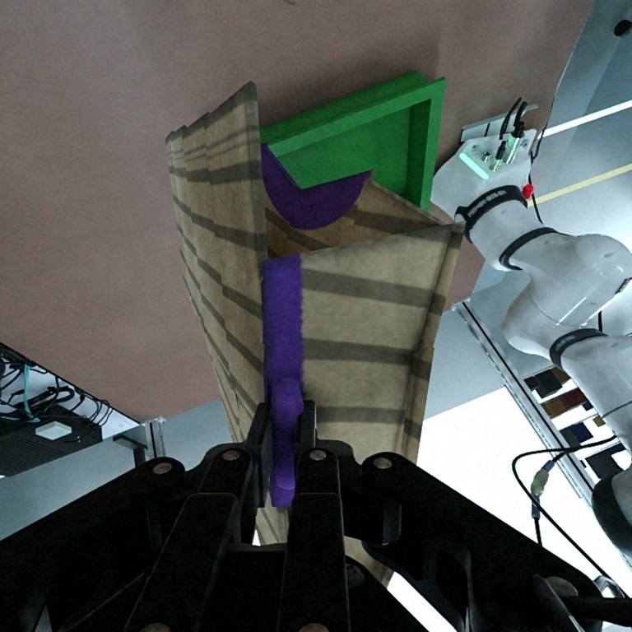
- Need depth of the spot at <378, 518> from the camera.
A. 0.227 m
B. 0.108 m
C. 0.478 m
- B. 0.108 m
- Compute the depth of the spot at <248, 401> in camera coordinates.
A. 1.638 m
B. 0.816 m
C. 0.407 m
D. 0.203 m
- D. 0.203 m
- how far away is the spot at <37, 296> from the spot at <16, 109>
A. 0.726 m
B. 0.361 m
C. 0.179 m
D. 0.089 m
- B. 0.361 m
